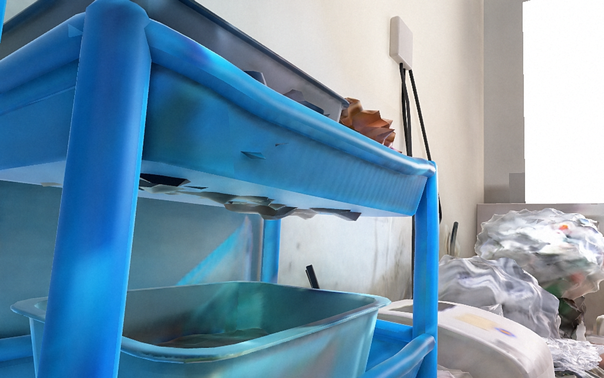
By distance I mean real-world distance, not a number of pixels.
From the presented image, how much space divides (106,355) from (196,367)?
0.047 meters

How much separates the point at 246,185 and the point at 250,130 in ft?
0.097

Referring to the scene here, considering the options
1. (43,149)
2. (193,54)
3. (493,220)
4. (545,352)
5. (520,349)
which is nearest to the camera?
(193,54)

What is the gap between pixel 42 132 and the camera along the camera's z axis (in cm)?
15.0

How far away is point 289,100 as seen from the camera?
172 mm

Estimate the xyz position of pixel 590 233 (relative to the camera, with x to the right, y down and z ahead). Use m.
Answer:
(0.627, 0.096, 0.862)

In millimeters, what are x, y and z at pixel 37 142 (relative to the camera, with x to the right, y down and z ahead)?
(-103, -18, 154)

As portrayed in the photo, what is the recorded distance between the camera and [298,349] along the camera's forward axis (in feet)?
0.631

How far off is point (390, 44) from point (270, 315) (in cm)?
59.4

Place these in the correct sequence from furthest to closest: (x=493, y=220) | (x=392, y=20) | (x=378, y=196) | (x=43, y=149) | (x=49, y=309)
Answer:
1. (x=493, y=220)
2. (x=392, y=20)
3. (x=378, y=196)
4. (x=43, y=149)
5. (x=49, y=309)

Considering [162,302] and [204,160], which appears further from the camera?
[162,302]

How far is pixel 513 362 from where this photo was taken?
0.407 metres

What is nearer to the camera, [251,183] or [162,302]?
[251,183]

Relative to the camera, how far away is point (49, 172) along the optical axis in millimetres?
183

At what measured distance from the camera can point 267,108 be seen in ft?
0.529

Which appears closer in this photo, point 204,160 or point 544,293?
point 204,160

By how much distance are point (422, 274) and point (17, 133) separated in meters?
0.285

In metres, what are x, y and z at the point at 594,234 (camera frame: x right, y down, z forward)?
(0.640, 0.100, 0.866)

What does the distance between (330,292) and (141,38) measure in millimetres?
246

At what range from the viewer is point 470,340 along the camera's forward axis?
43.3 centimetres

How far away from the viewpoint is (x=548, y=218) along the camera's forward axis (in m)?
0.904

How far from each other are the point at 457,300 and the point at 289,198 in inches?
21.70

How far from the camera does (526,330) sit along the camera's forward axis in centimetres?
52.7
